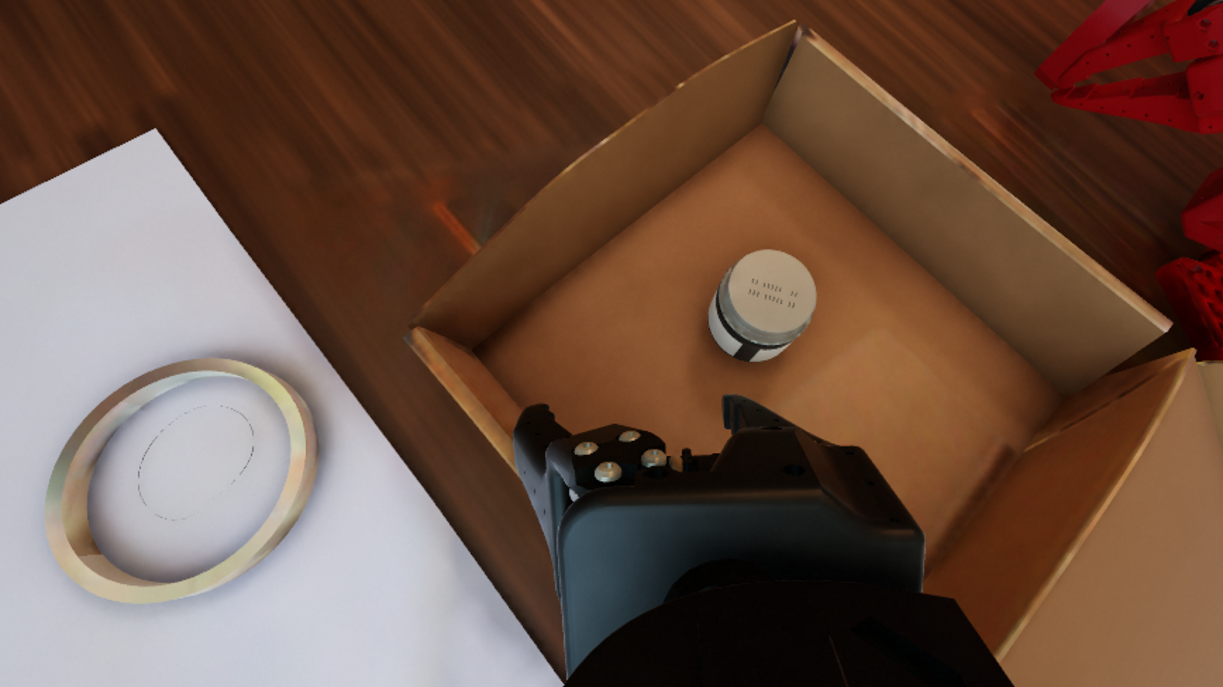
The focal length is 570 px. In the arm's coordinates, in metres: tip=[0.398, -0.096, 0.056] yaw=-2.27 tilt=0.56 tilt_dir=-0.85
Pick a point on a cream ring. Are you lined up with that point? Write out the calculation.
Cream ring: pixel (75, 487)
Where the gripper would land: (666, 426)
Error right in the picture ≈ -0.232 m
Error up in the picture ≈ -0.027 m
Picture right, in the arm's axes = (cos(yaw), sin(yaw)) = (cos(-2.27), sin(-2.27)) = (-0.644, -0.765)
Picture up, in the arm's axes = (-sin(yaw), cos(yaw)) = (0.765, -0.644)
Move = error right · picture right + error up · picture up = -0.232 · (-0.644, -0.765) + (-0.027) · (0.765, -0.644) = (0.129, 0.195) m
New position = tip + move = (0.398, -0.096) + (0.129, 0.195) = (0.527, 0.099) m
Distance to move = √(0.129² + 0.195²) = 0.234 m
Lined up (within 0.02 m)? 0.234 ≥ 0.02, so no
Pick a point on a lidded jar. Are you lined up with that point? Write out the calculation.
Lidded jar: pixel (726, 342)
Where the gripper would land: (666, 426)
Error right in the picture ≈ 0.025 m
Error up in the picture ≈ 0.035 m
Picture right, in the arm's axes = (cos(yaw), sin(yaw)) = (cos(-2.27), sin(-2.27)) = (-0.644, -0.765)
Picture up, in the arm's axes = (-sin(yaw), cos(yaw)) = (0.765, -0.644)
Move = error right · picture right + error up · picture up = 0.025 · (-0.644, -0.765) + 0.035 · (0.765, -0.644) = (0.011, -0.042) m
New position = tip + move = (0.398, -0.096) + (0.011, -0.042) = (0.409, -0.138) m
Distance to move = √(0.011² + (-0.042)²) = 0.043 m
Lined up (within 0.02 m)? 0.043 ≥ 0.02, so no
